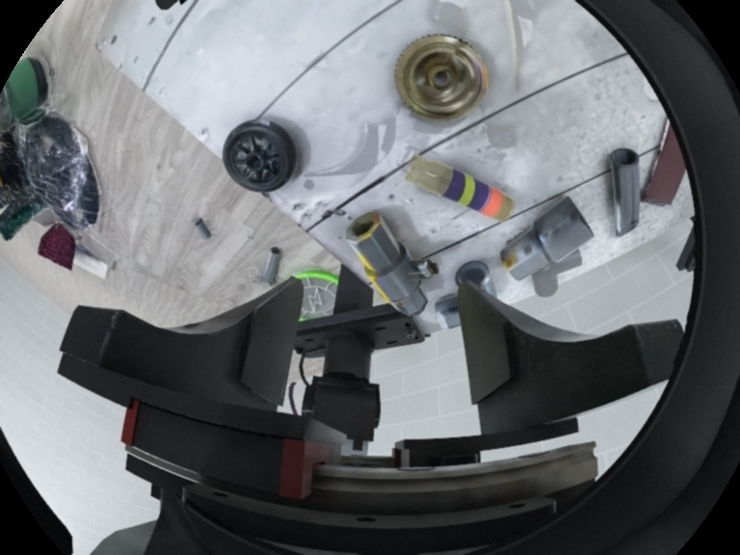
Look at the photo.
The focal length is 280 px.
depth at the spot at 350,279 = 435 mm
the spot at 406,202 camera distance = 222 mm
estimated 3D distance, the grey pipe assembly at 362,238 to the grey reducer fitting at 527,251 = 135 mm
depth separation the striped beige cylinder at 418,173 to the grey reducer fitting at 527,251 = 31 mm
